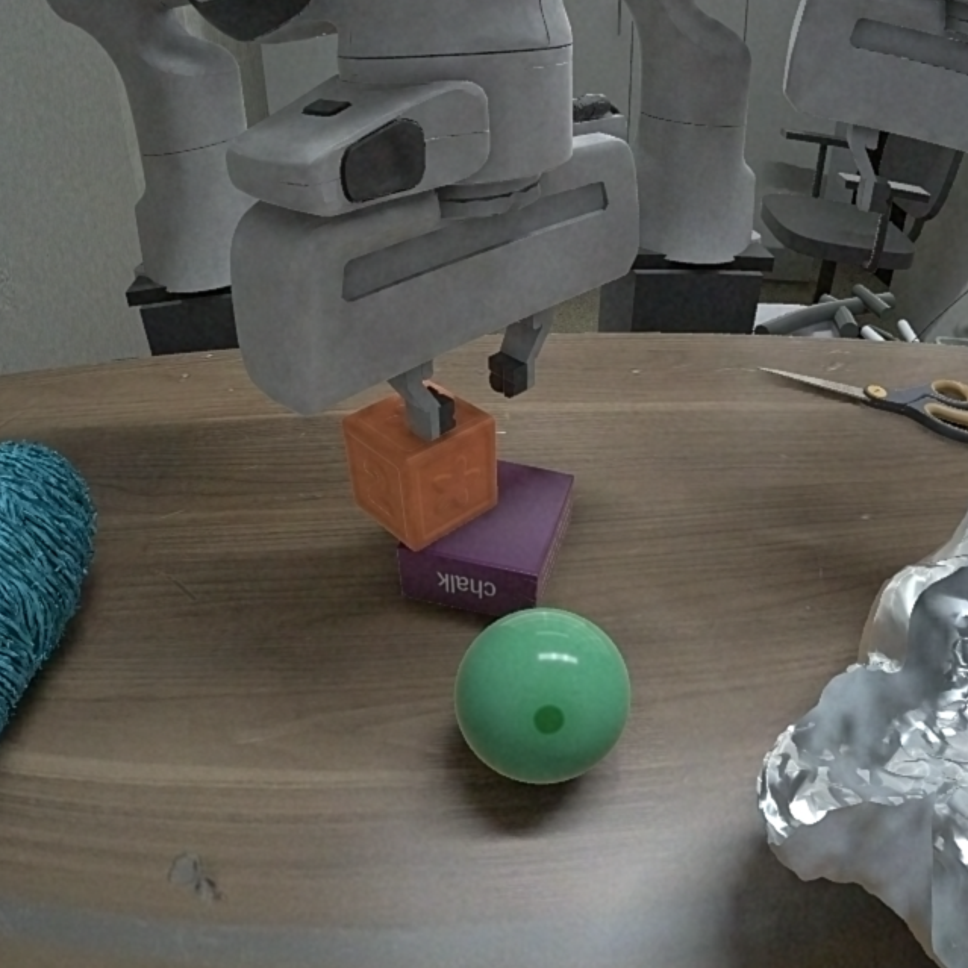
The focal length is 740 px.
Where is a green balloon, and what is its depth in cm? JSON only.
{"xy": [527, 721], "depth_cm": 25.6}
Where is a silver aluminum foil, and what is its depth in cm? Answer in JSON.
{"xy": [923, 770], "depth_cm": 26.6}
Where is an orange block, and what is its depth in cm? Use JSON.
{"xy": [394, 494], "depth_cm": 34.6}
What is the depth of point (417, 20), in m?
0.202
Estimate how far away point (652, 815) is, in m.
0.282
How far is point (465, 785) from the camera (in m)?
0.298
